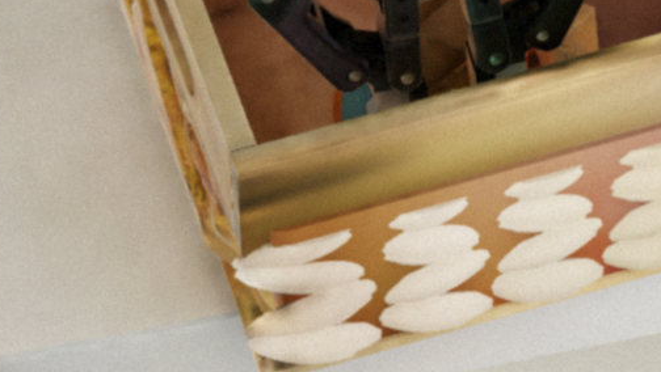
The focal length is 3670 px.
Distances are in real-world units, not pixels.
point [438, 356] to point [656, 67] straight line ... 0.18 m
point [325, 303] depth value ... 1.29 m
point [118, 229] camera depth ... 1.36 m
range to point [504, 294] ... 1.32 m
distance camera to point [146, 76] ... 1.38 m
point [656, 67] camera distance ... 1.25 m
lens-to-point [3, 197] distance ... 1.38 m
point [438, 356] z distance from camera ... 1.38 m
